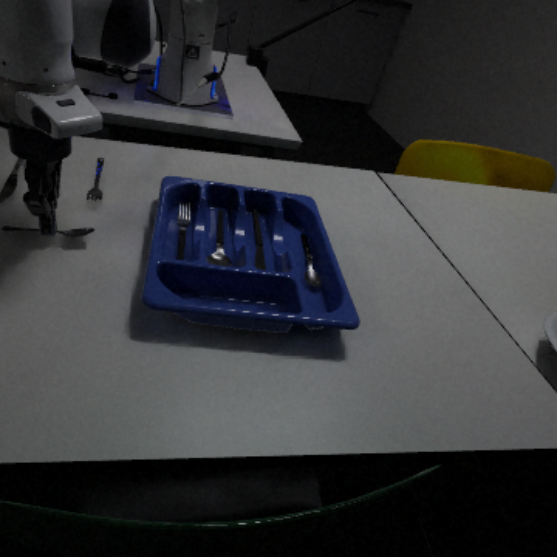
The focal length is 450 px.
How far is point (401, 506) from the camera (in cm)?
123.3
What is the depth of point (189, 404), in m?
0.496
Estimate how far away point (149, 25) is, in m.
0.554
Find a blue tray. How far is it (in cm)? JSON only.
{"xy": [260, 291], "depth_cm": 64.4}
